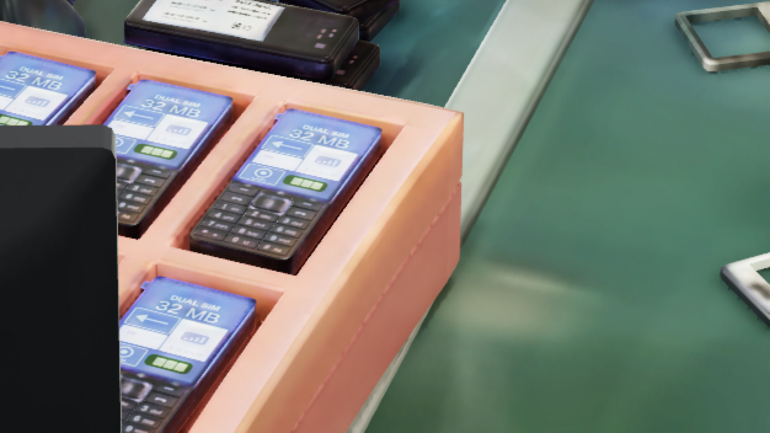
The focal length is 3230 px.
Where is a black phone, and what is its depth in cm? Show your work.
Location: (282, 27)
Edges: (131, 11), (350, 50)
Size in the image = sqrt((350 - 131)^2 + (50 - 11)^2) = 222 px
Actual size ≈ 11.4 cm
Depth = focal length * actual size / size in the image = 3230 * 11.4 / 222 = 165.9 cm
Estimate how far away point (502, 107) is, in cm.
160.4
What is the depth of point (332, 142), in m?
1.42
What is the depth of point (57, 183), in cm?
93.2
